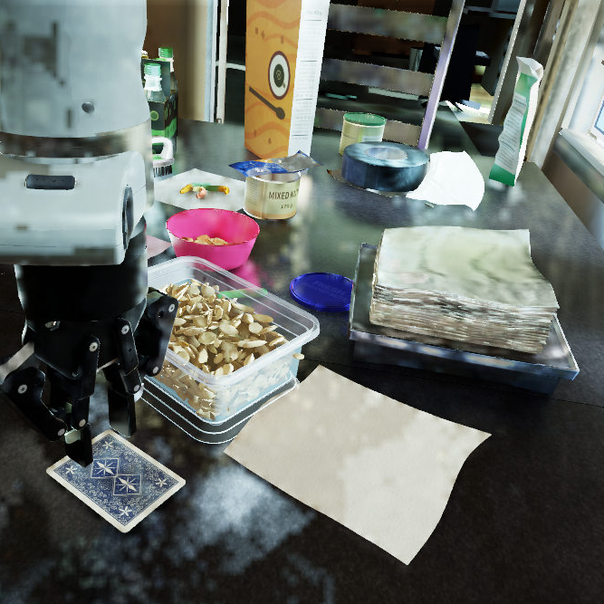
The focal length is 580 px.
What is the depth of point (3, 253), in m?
0.248
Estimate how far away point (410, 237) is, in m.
0.672
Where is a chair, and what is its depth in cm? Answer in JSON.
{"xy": [400, 132], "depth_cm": 165.2}
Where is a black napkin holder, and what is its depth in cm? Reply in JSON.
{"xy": [555, 356], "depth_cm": 57.5}
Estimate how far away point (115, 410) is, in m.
0.429
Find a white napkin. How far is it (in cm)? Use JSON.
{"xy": [346, 455], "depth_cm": 48.4}
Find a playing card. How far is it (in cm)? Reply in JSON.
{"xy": [130, 477], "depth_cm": 44.6}
